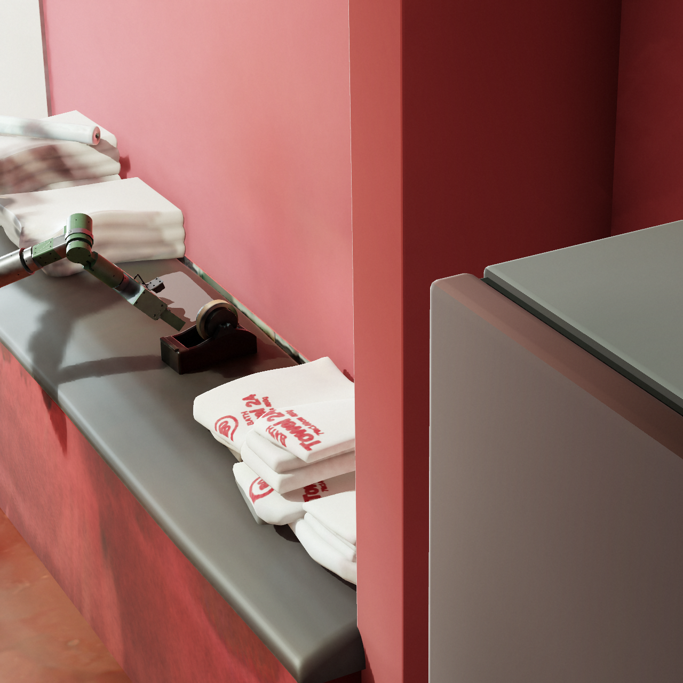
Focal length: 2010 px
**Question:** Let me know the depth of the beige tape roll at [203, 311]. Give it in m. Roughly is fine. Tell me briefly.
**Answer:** Around 4.3 metres.

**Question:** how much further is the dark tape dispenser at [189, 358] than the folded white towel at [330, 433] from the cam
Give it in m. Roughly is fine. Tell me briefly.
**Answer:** 0.6 metres behind.

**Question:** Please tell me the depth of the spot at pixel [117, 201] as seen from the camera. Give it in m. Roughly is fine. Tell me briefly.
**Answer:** The spot at pixel [117, 201] sits about 4.8 metres away.

